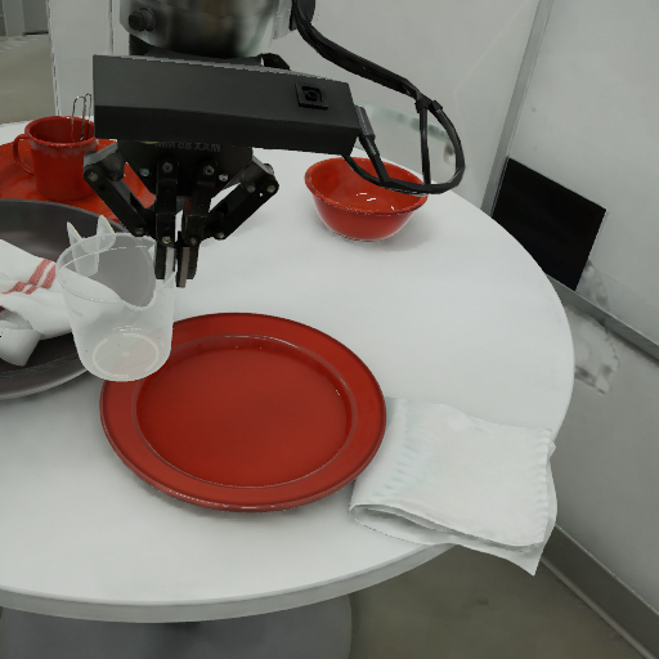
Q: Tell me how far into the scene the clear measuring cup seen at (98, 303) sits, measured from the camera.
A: 19.4 inches
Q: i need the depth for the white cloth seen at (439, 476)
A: 25.1 inches
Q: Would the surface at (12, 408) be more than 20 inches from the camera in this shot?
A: yes
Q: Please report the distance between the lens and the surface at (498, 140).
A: 51.9 inches
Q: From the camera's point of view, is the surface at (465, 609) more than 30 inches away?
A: yes
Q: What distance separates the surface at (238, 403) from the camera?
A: 27.5 inches
